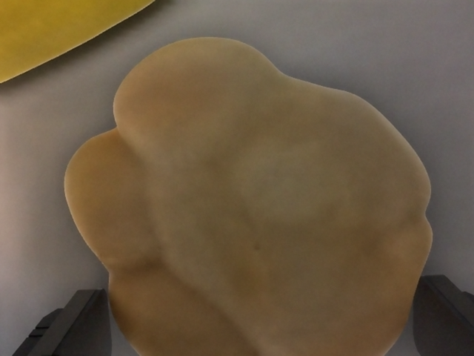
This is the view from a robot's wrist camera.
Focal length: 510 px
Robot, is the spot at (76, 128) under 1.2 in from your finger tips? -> No.
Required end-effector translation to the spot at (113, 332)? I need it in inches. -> 1.9 in to the left / 0.6 in down / 0.6 in forward.
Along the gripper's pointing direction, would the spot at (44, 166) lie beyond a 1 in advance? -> No.
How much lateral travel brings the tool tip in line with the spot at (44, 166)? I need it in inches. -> 2.6 in to the left.
